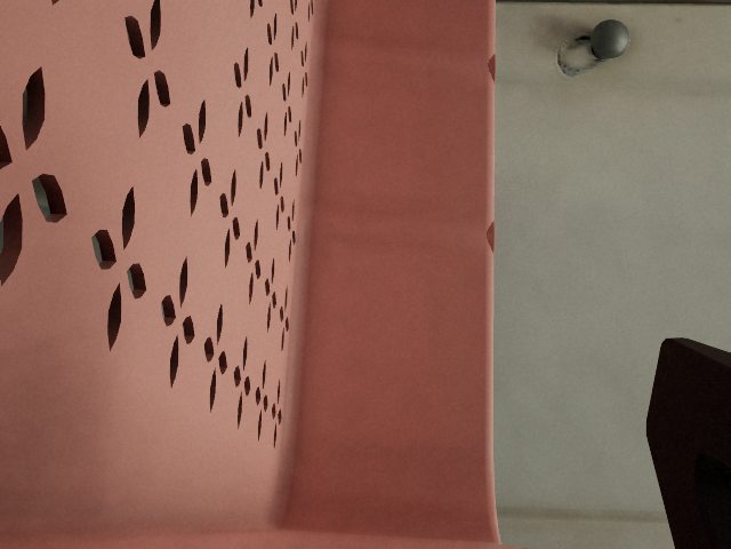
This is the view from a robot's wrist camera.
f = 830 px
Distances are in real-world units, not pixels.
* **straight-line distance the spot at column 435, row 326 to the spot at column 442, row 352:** 1cm
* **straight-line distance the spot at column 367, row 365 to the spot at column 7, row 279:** 21cm
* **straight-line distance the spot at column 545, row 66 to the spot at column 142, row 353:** 66cm
